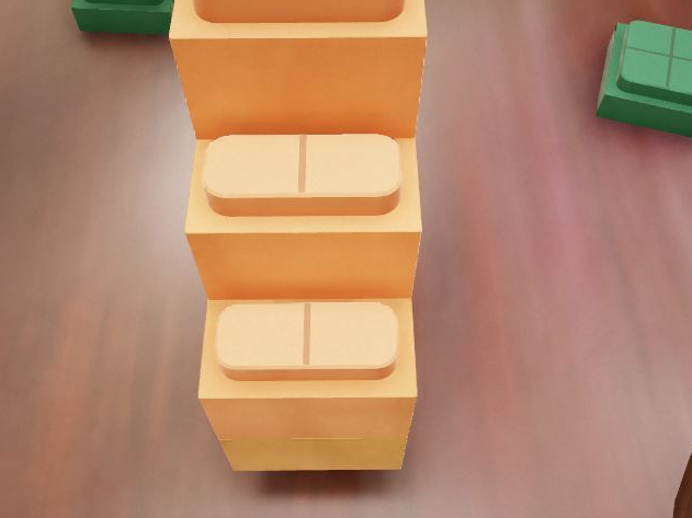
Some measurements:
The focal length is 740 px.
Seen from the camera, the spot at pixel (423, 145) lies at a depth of 21.5cm.
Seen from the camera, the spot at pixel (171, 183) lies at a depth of 20.8cm.
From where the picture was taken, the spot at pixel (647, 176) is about 20.8cm away.
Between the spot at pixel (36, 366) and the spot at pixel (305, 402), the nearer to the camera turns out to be the spot at pixel (305, 402).
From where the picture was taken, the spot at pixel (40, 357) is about 18.0cm away.
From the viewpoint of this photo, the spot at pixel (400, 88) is 9.7cm away.
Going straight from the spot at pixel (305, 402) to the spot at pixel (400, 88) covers 4.6cm.
